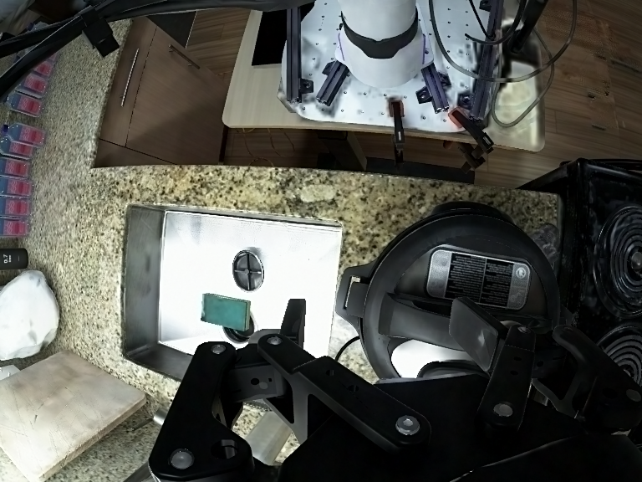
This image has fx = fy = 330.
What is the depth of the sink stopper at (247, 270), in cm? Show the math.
Real span ≈ 9.8 cm
Edges: (247, 250), (247, 292)
Apparent span = 292 − 250 = 42 px
Distance = focal length × real span / apparent span = 330 × 9.8 / 42 = 77.0 cm
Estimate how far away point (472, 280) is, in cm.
29.1
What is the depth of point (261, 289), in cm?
75.9
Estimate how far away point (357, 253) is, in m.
0.551
